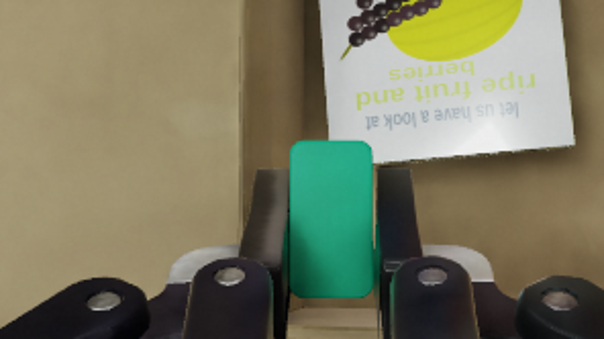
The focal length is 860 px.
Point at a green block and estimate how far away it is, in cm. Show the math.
Location: (345, 244)
Endpoints: (331, 141), (331, 297)
Size in the image = 297 - 141 = 156 px
True size ≈ 2.8 cm
Distance = focal length * true size / size in the image = 860 * 2.8 / 156 = 15.4 cm
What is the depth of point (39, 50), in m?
0.271
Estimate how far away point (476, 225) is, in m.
0.325
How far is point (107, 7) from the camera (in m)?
0.276
